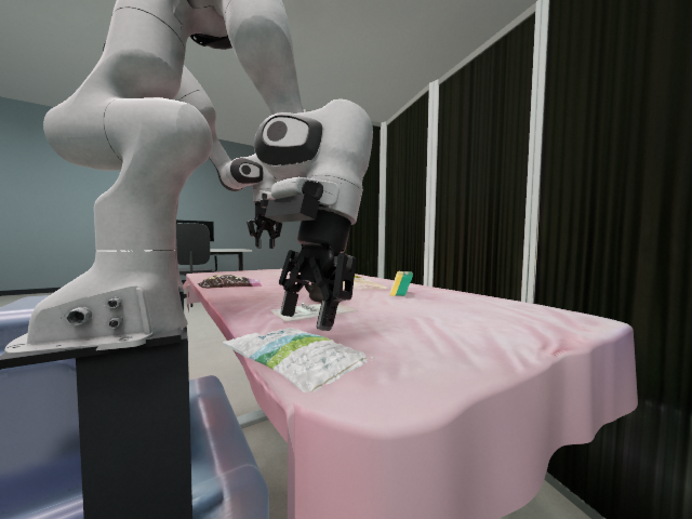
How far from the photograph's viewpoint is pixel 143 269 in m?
0.449

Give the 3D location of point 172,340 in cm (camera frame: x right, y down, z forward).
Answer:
(-27.6, 12.8, 44.7)

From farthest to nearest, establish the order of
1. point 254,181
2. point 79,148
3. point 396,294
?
1. point 254,181
2. point 396,294
3. point 79,148

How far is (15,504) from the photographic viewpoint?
509 millimetres

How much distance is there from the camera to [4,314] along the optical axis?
1.678ft

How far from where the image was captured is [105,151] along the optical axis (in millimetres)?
440

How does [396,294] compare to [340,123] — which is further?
[396,294]

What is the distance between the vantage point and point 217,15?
1.769 ft

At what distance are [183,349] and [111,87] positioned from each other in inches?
17.29

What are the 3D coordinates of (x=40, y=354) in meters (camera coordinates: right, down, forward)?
(-0.404, 0.125, 0.372)

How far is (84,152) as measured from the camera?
0.443 metres

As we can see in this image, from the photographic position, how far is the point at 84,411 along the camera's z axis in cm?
41.0

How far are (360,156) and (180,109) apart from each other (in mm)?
286

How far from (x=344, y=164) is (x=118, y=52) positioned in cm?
40.6

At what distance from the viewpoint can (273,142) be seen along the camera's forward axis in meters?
0.404

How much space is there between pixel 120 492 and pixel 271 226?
802 millimetres

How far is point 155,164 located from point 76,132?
0.123m

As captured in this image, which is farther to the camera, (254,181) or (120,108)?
(254,181)

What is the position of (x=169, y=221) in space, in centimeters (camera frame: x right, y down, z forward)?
(-30.4, -6.6, 48.3)

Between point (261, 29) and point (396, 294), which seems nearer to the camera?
point (261, 29)

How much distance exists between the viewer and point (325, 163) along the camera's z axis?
0.402 m

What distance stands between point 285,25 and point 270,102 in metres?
0.122

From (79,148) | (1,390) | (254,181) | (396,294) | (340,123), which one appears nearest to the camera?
(340,123)
